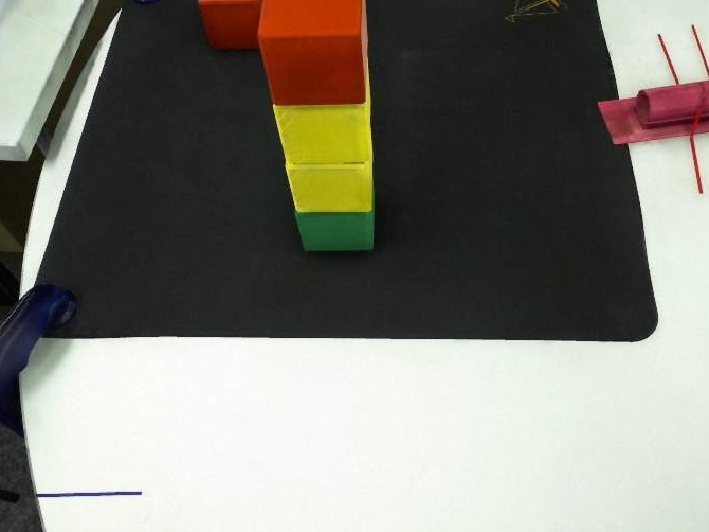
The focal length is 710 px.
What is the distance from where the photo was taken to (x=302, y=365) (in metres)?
0.470

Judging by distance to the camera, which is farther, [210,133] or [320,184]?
[210,133]

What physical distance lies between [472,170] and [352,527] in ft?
0.887

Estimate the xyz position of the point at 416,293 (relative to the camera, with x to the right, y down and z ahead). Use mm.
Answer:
(43, 18, 489)

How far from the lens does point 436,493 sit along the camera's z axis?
1.390ft

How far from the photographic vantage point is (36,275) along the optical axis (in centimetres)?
52.0

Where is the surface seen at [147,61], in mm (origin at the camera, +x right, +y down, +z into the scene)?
(-180, -177, 620)

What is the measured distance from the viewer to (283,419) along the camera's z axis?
17.83 inches

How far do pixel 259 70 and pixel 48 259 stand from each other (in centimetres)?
23.1

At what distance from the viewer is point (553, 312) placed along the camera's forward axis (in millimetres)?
474

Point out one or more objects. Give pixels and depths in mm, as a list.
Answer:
- blue clamp [8,334]: 456 mm
- pink tube [665,110]: 529 mm
- red cube [308,53]: 346 mm
- green cube [337,237]: 492 mm
- yellow cube [345,190]: 441 mm

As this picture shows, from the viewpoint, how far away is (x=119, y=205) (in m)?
0.544

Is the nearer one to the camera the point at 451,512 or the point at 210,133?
the point at 451,512

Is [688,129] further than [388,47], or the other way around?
[388,47]

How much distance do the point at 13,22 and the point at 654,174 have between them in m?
0.548

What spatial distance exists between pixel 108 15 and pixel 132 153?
1.750 ft

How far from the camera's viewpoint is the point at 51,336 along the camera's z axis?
491 millimetres

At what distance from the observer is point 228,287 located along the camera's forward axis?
50.1 cm
